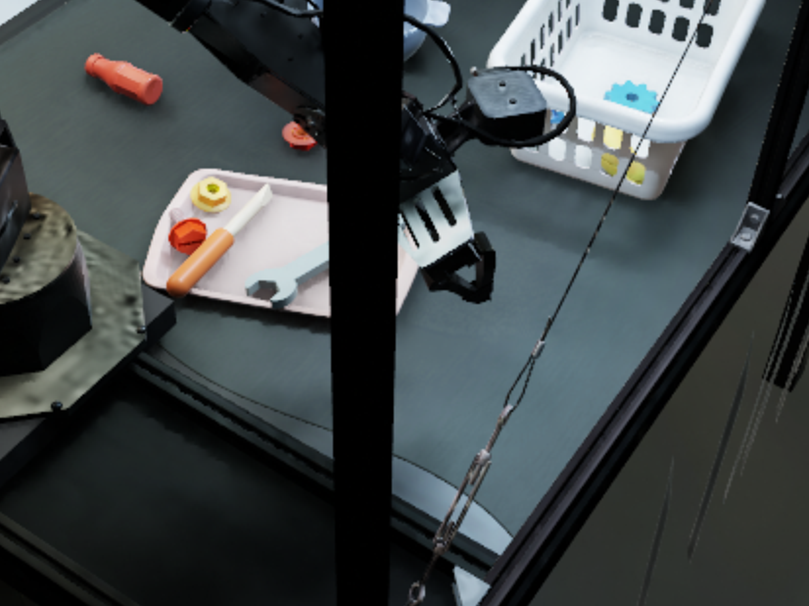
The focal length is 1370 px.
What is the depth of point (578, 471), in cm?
102.1
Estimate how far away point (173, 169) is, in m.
1.248
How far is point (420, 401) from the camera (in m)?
1.076
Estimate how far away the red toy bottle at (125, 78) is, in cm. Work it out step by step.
Real size ≈ 7.9 cm
Opposite edges: (86, 60), (160, 95)
Apparent size = √((160 - 86)² + (95 - 60)²) = 82 px
Distance = focal length · real size / apparent size = 1370 · 7.9 / 82 = 132.0 cm
